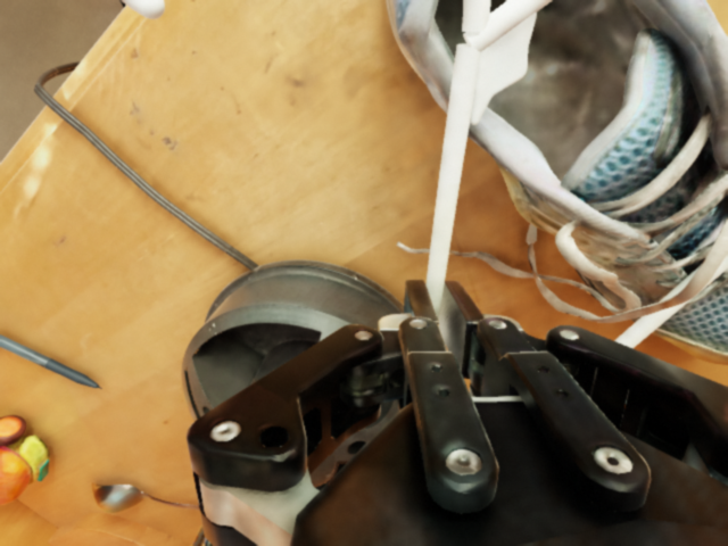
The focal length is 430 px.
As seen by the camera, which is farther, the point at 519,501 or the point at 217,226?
the point at 217,226

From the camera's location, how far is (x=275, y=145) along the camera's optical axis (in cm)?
25.3

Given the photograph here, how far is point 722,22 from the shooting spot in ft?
0.631

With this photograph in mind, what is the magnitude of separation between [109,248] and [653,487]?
0.337m

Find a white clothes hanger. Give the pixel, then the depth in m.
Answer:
[471, 93], 0.124 m

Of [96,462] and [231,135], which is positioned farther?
[96,462]

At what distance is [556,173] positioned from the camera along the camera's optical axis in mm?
216

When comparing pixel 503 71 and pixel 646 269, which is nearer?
pixel 503 71

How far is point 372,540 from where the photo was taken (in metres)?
0.065

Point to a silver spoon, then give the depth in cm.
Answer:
(115,497), 44.6 cm

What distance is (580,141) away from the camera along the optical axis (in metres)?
0.207

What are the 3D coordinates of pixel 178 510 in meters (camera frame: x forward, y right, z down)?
(0.468, -0.202, 0.258)

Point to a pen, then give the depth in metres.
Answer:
(81, 377), 0.377 metres

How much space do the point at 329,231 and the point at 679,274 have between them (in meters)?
0.182

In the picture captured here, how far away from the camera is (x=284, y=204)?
0.889ft

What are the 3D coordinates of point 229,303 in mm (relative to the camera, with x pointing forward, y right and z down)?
(272, -85, 19)

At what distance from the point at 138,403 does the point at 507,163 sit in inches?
15.19

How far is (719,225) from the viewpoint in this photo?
0.531ft

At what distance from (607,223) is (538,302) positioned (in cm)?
14.5

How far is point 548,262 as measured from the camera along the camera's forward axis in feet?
0.854
